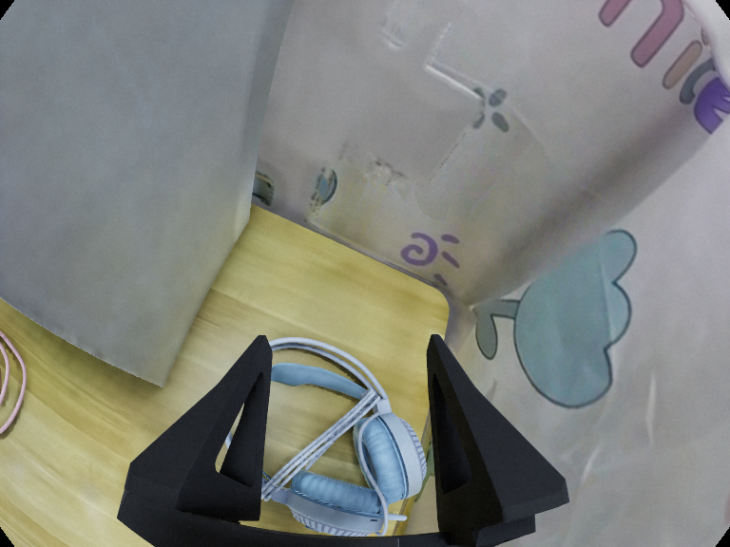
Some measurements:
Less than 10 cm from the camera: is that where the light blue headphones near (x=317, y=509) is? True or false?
False.

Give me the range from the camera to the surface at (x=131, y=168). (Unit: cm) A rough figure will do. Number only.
11

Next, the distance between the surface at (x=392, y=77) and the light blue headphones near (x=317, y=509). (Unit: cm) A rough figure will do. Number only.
37

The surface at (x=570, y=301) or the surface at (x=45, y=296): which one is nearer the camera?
surface at (x=45, y=296)

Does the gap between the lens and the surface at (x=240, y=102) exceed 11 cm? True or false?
True.

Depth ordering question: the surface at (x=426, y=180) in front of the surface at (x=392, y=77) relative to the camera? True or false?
False.

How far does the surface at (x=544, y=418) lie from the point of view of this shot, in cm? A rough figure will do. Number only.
19

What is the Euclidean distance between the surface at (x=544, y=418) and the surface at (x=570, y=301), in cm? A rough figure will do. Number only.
10

